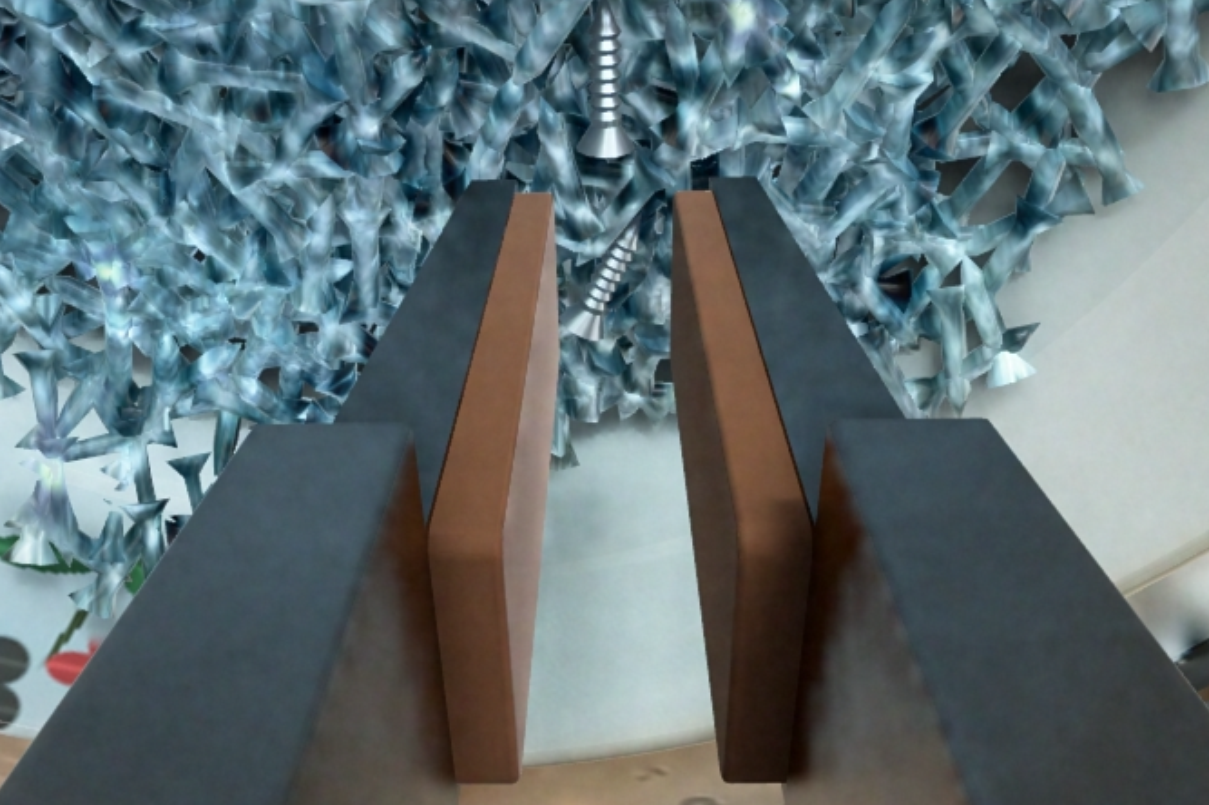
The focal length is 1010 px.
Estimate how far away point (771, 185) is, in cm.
9.6
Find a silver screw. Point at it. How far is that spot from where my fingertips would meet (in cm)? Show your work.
Where the fingertips would meet: at (614, 276), depth ~ 8.4 cm
Silver screw: at (608, 102), depth ~ 9.0 cm
Forward = object depth - fingertip depth = 9.0 - 8.4 = 0.6 cm
Right of the fingertips ~ 0.0 cm
Down from the fingertips ~ -1.6 cm
Straight-line distance = sqrt(forward**2 + right**2 + down**2) = sqrt(0.6**2 + 0.0**2 + (-1.6)**2) = 1.7 cm
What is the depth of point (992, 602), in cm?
2.8
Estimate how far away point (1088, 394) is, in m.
0.102
